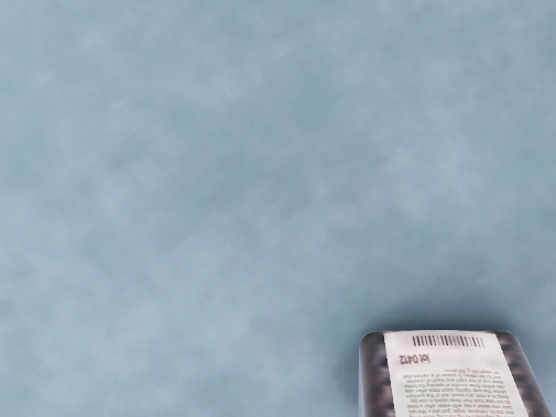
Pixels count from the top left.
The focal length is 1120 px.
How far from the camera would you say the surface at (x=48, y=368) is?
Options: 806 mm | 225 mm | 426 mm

426 mm

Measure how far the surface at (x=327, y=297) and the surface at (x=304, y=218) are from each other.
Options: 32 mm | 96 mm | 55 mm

32 mm

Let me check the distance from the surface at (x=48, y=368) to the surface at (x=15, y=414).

24 mm

